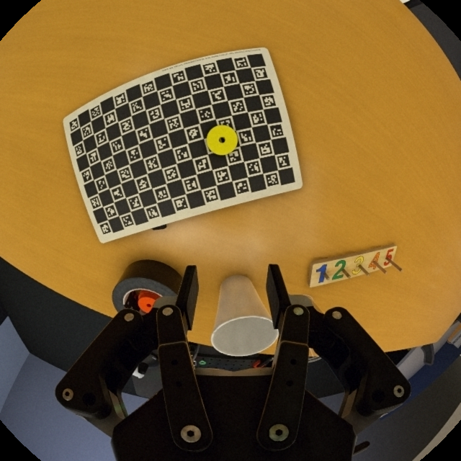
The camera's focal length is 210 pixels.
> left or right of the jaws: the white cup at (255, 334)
right
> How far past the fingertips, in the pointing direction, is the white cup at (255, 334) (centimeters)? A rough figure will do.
7 cm
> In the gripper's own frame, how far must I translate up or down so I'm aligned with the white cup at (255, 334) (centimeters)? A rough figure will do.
18 cm down
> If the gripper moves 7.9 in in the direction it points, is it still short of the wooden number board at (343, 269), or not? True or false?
false
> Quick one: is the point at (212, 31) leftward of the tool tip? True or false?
true
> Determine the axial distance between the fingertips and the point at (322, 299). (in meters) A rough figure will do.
0.17 m
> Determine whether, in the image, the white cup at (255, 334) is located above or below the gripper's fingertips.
below
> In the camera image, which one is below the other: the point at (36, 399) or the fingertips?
the point at (36, 399)
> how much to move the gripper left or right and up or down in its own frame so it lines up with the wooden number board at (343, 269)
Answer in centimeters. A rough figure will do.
20 cm to the right, 12 cm down
